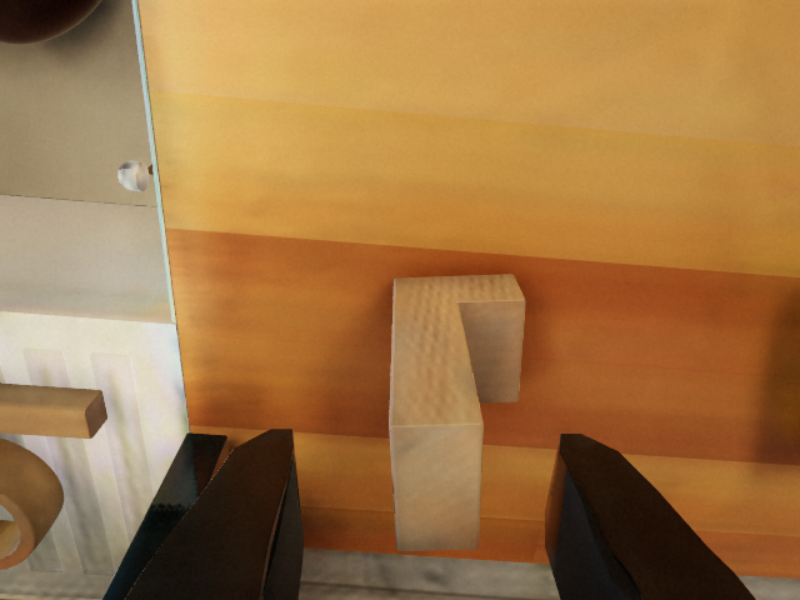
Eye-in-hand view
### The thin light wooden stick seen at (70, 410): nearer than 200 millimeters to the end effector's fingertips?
Yes

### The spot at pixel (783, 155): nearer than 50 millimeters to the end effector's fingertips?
No

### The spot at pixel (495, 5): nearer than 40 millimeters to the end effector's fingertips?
No

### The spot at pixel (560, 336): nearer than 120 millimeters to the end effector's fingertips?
Yes

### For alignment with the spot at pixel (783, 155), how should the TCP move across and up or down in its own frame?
80 millimeters right, then 56 millimeters up

